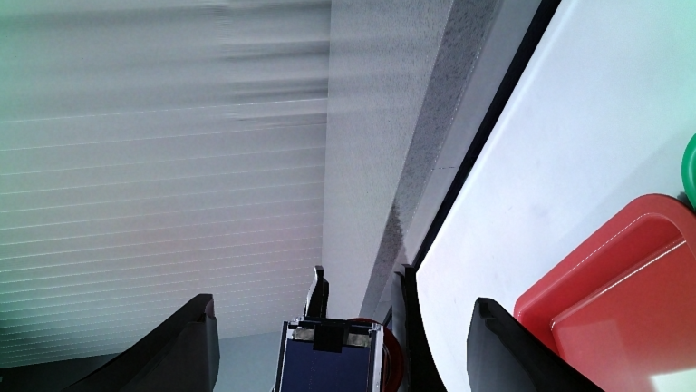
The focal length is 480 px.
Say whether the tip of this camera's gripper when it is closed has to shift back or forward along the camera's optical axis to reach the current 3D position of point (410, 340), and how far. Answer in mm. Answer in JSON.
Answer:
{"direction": "forward", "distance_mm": 75}

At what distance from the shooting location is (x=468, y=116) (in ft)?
1.76

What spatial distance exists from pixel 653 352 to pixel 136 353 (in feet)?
1.15

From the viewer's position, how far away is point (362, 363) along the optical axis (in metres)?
0.14

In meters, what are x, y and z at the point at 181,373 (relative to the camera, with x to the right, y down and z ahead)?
(-0.032, 0.035, 0.093)

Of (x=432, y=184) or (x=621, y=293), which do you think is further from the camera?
(x=432, y=184)

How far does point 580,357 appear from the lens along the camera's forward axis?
16.11 inches

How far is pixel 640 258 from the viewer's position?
322 mm

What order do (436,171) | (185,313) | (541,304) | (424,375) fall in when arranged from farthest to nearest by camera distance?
(436,171) → (541,304) → (424,375) → (185,313)

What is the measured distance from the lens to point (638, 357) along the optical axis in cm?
33.9

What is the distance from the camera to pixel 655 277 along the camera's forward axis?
0.32m

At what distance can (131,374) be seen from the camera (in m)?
0.08

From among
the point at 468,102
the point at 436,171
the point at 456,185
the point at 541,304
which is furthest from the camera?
the point at 456,185

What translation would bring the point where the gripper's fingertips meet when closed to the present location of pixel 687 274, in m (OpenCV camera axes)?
(0.207, 0.015, 0.169)

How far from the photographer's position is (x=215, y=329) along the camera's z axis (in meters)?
0.12

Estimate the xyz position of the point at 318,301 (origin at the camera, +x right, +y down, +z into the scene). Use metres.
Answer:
(-0.012, 0.043, 0.193)

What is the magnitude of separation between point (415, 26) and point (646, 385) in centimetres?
35.8

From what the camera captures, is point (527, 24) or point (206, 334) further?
point (527, 24)

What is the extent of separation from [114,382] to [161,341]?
0.01 metres

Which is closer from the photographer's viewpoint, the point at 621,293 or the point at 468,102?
the point at 621,293

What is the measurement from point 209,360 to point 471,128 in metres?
0.50

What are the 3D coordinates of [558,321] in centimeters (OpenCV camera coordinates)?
(19.3, 11.5, 43.8)

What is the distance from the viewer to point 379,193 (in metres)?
0.74

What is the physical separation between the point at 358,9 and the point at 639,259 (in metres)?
0.59

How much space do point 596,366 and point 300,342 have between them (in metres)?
0.34

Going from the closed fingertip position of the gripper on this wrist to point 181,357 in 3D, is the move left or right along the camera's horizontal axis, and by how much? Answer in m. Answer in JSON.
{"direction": "left", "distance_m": 0.031}

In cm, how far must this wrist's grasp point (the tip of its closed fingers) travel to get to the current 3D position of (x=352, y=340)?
2.4
